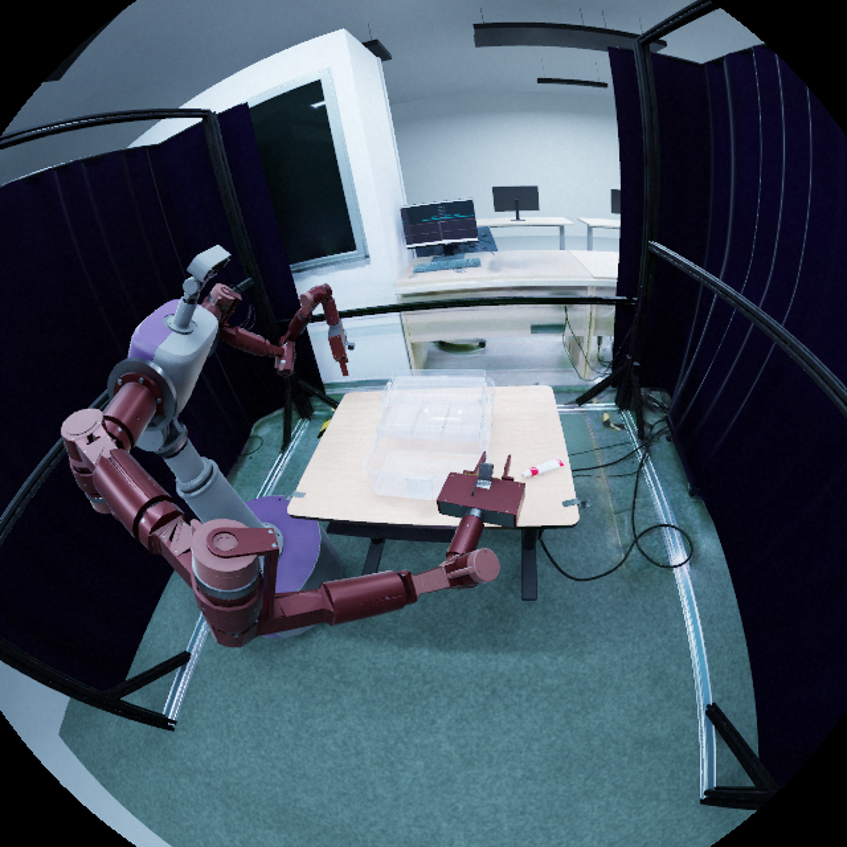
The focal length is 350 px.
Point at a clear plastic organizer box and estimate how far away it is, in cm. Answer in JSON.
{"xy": [436, 429], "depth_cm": 93.9}
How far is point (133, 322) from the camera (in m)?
1.252
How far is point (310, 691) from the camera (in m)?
1.007
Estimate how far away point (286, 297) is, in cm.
186.5
